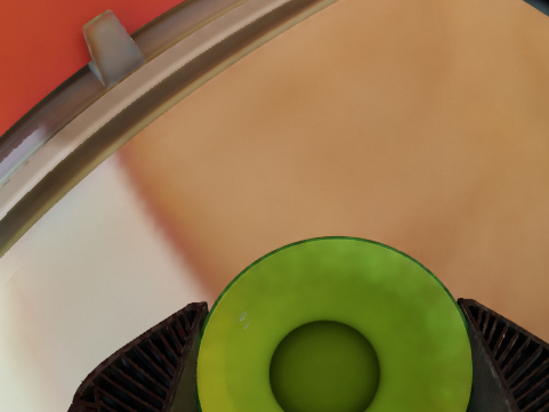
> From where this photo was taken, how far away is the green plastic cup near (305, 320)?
approximately 16.3 cm
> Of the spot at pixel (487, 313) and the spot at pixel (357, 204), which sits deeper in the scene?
the spot at pixel (357, 204)
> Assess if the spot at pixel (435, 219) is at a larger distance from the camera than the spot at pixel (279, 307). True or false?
true
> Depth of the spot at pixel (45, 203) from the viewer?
approximately 36.7 cm
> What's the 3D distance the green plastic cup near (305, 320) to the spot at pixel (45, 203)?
approximately 34.5 cm
